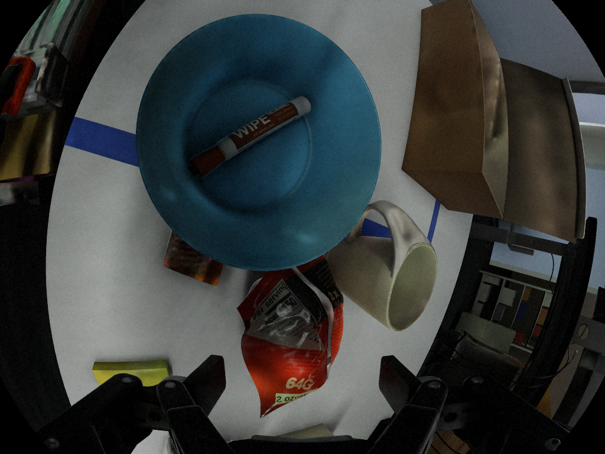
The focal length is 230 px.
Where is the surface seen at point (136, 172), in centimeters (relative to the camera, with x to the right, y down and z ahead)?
(-12.9, -4.2, 14.5)

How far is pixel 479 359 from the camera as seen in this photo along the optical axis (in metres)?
0.947

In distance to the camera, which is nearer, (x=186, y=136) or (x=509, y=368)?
(x=186, y=136)

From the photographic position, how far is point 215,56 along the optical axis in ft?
0.398

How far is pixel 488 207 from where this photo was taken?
0.289 meters

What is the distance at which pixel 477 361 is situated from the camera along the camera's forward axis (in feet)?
3.123

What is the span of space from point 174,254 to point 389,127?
0.291m

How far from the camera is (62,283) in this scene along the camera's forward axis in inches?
4.58

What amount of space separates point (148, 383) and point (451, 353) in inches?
49.86

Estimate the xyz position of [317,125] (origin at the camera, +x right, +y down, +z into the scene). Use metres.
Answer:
(0.015, -0.098, 0.209)

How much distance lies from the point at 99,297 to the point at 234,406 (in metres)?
0.207

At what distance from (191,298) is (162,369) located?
0.262ft

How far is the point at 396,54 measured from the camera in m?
0.270

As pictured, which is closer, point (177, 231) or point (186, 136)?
point (177, 231)

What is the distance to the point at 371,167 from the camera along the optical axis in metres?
0.183

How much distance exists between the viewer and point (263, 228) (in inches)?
6.93

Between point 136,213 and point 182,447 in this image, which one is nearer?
point 182,447

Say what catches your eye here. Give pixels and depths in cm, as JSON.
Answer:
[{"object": "cardboard box", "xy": [459, 149], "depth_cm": 22.9}, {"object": "red snack bag", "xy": [276, 349], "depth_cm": 15.7}, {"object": "brown marker", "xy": [301, 107], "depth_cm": 18.7}]
